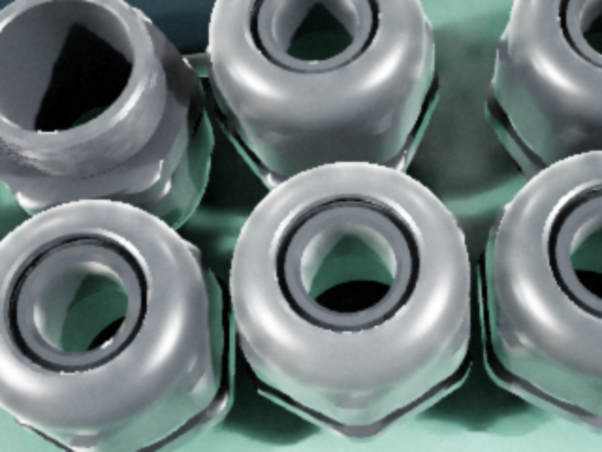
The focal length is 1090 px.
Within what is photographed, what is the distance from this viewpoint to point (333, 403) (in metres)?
0.173

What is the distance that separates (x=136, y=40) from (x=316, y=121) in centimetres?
3.5

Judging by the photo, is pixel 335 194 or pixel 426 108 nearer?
pixel 335 194

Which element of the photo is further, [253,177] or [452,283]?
[253,177]

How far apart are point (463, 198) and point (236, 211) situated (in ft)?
0.155

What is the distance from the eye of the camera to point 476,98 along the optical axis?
23.2 centimetres

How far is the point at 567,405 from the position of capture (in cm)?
18.5

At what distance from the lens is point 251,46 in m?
0.187

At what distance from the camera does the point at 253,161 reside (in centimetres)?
20.8

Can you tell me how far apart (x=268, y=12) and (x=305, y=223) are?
0.041 metres

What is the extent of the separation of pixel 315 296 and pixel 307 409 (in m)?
0.033

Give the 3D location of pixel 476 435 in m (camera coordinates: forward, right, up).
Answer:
(0.206, 0.033, -0.040)

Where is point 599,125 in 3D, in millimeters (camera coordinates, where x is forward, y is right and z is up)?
(180, 50, 17)

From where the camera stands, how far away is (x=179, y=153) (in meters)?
0.202

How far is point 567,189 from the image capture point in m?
0.171

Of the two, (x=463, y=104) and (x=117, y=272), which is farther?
(x=463, y=104)

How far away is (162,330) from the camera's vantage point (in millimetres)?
169
